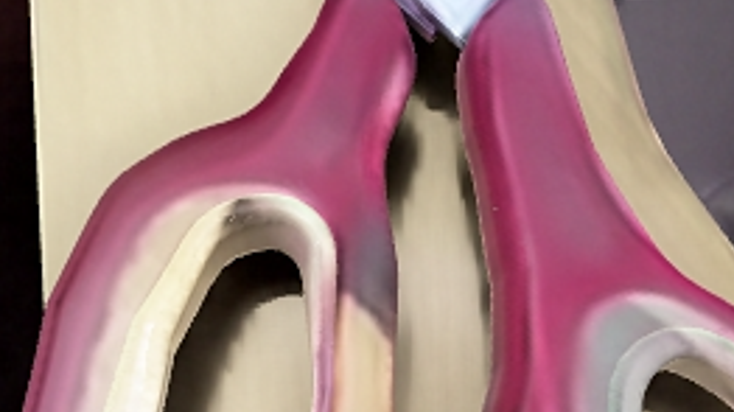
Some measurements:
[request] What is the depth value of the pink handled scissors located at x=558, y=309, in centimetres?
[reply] 12.2 centimeters
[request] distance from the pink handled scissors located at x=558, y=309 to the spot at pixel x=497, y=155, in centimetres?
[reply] 2.1 centimeters
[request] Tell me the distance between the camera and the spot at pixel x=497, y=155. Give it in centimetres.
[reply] 13.0 centimeters
